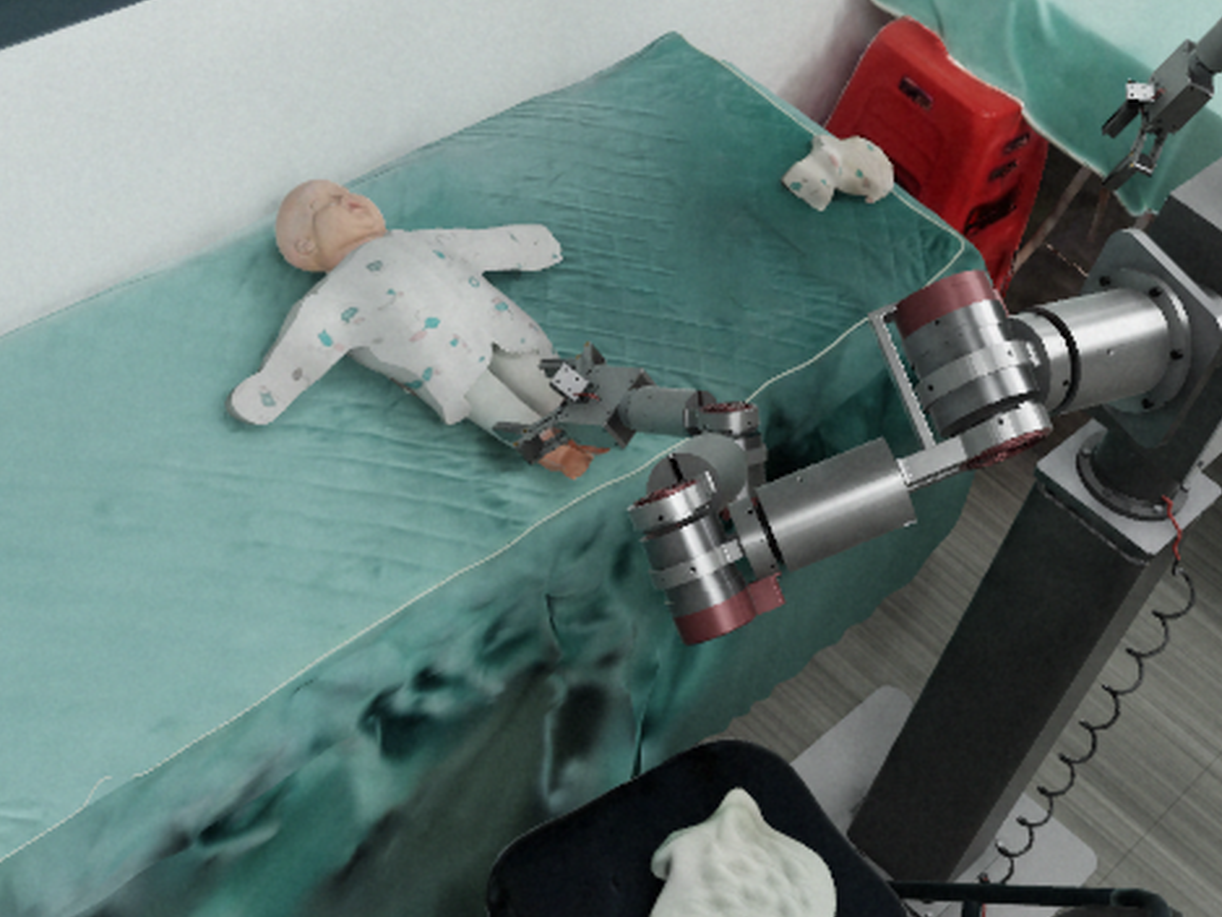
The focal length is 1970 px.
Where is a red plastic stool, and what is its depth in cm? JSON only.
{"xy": [983, 121], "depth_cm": 314.8}
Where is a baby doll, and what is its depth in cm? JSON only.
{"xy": [459, 326], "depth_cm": 228.5}
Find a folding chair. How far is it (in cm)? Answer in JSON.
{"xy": [590, 897], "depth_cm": 222.0}
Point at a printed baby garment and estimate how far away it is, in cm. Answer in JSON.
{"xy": [819, 175], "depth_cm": 273.3}
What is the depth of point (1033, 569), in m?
2.317
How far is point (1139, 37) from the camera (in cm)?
313.0
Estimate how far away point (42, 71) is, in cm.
203.5
